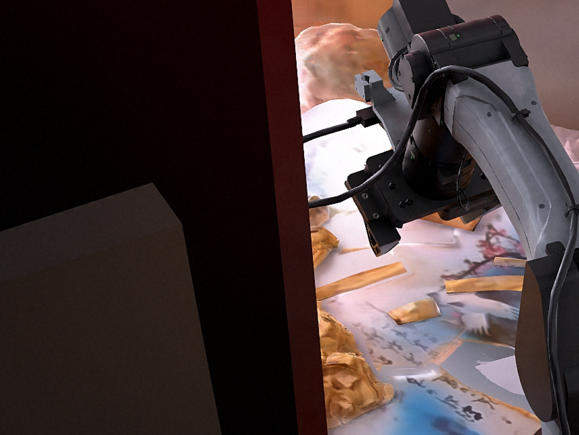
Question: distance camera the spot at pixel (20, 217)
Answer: Approx. 1.43 m

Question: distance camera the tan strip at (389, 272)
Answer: Approx. 1.96 m

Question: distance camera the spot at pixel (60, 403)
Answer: Approx. 0.92 m

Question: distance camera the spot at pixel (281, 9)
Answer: Approx. 1.17 m

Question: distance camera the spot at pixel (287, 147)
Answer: Approx. 1.24 m

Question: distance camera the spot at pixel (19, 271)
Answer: Approx. 0.88 m

